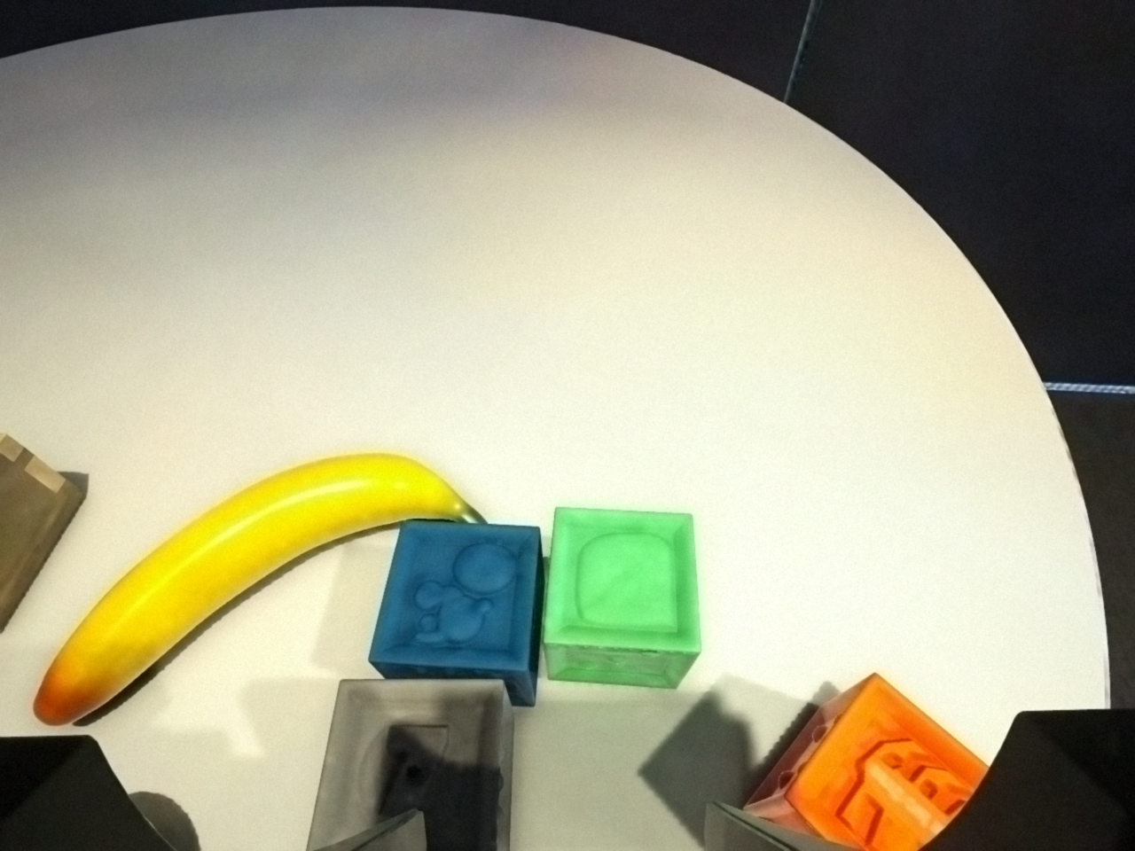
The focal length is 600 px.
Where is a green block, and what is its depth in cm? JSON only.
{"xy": [600, 634], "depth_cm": 21.0}
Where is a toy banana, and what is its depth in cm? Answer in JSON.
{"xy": [310, 521], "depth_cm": 26.2}
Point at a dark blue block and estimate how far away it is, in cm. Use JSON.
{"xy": [462, 590], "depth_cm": 22.0}
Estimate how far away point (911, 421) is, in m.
0.33
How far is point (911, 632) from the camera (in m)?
0.26
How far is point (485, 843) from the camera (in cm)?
17.3
